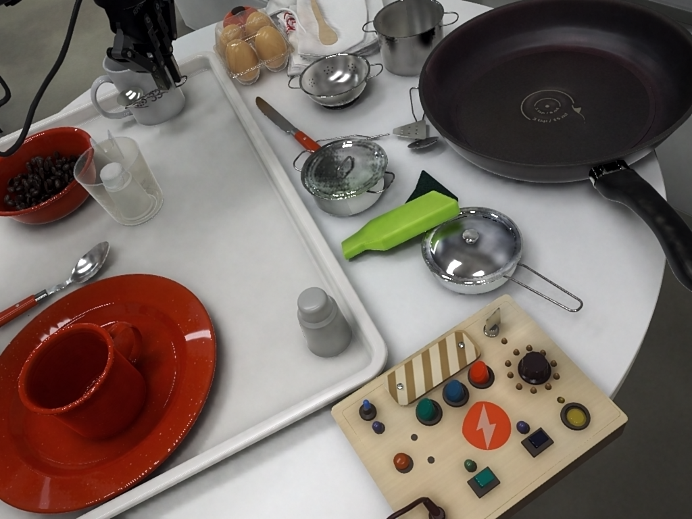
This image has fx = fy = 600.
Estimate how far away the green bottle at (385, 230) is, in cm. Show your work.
Real span ≈ 13.0 cm
Edge pixels: (342, 252), (453, 198)
Span in the image = √((453 - 342)² + (252 - 198)²) = 123 px
Distance = focal length · real span / span in the image = 600 · 13.0 / 123 = 63.4 cm
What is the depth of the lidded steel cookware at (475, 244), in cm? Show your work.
Real span ≈ 9.5 cm
Edge pixels: (435, 271), (511, 222)
Span in the image = √((511 - 435)² + (271 - 222)²) = 90 px
Distance = focal length · real span / span in the image = 600 · 9.5 / 90 = 63.3 cm
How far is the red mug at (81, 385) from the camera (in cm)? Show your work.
Real span ≈ 10.6 cm
Edge pixels: (79, 323), (83, 435)
Span in the image = √((83 - 79)² + (435 - 323)²) = 112 px
Distance = focal length · real span / span in the image = 600 · 10.6 / 112 = 56.8 cm
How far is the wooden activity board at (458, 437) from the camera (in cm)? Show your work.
Real span ≈ 19.3 cm
Edge pixels: (379, 489), (573, 362)
Span in the image = √((573 - 379)² + (489 - 362)²) = 232 px
Distance = focal length · real span / span in the image = 600 · 19.3 / 232 = 49.9 cm
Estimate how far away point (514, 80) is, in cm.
77.3
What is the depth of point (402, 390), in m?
0.516
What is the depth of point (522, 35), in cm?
80.6
